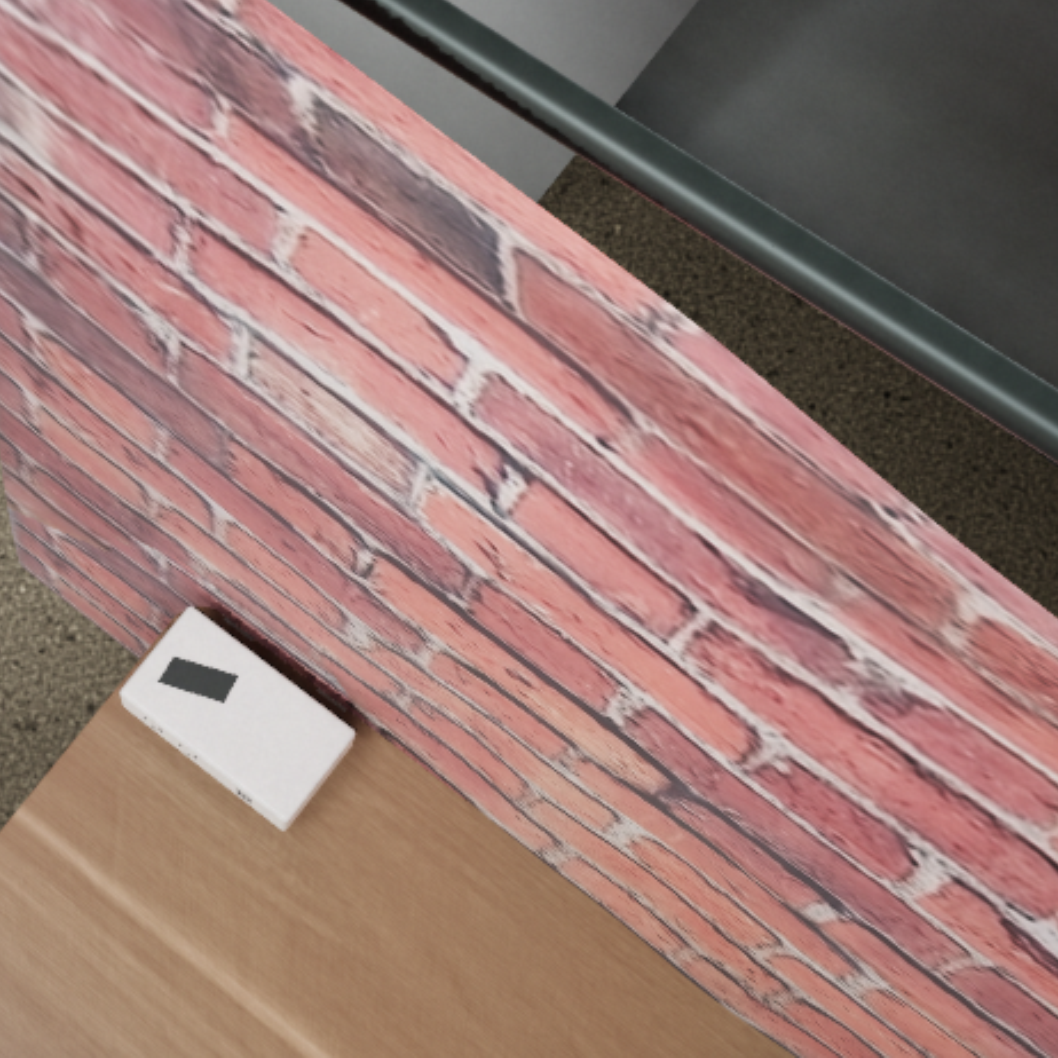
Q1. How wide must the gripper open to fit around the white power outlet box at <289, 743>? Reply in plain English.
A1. I'd estimate 0.08 m.

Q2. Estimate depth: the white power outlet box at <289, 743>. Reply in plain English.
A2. 1.40 m or so.

